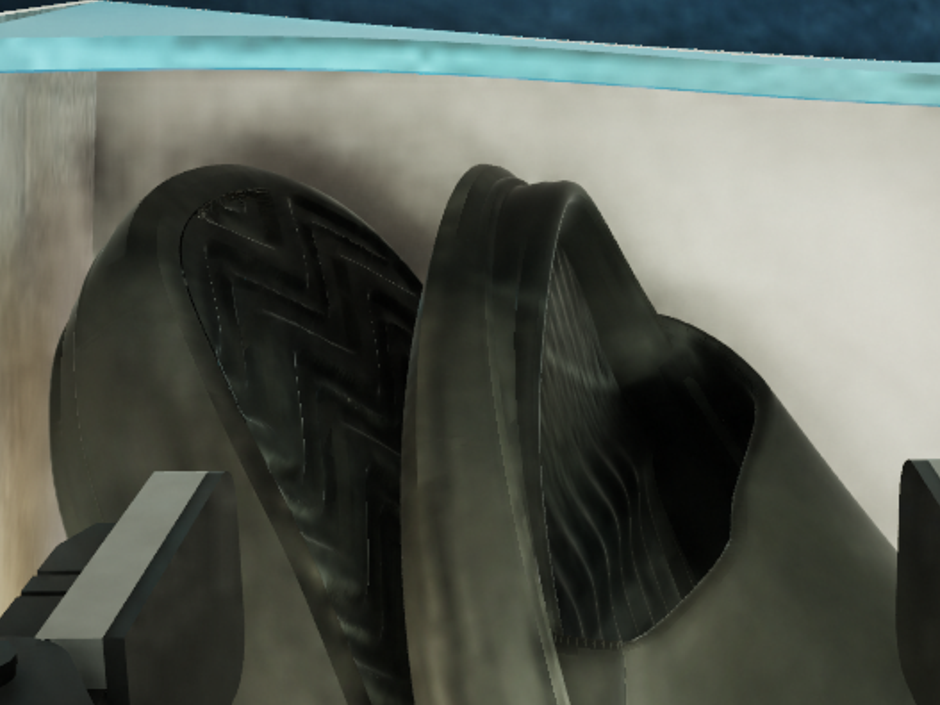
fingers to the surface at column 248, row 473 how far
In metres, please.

~0.052 metres

